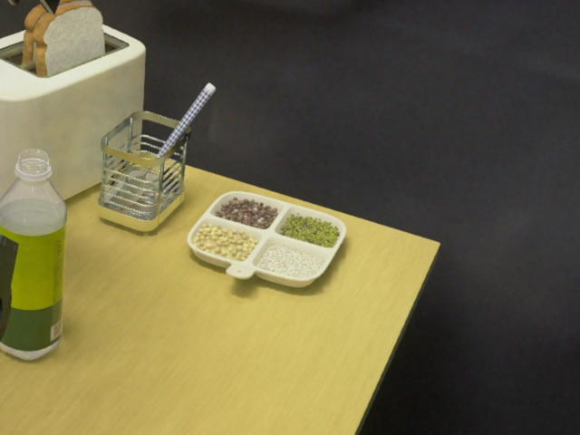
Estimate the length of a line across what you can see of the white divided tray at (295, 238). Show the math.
Actual size ≈ 16.1 cm
Edge pixels: (196, 222), (331, 259)
Size in pixels = √((331 - 196)² + (259 - 222)²) = 140 px
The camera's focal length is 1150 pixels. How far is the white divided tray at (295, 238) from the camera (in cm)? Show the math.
Depth = focal length · actual size / size in pixels = 1150 · 16.1 / 140 = 132.2 cm
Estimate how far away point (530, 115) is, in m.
1.398
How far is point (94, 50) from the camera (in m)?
1.346
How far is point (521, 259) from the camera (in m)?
1.434
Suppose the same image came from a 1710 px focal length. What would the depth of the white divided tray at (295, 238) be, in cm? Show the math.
Depth = focal length · actual size / size in pixels = 1710 · 16.1 / 140 = 196.7 cm
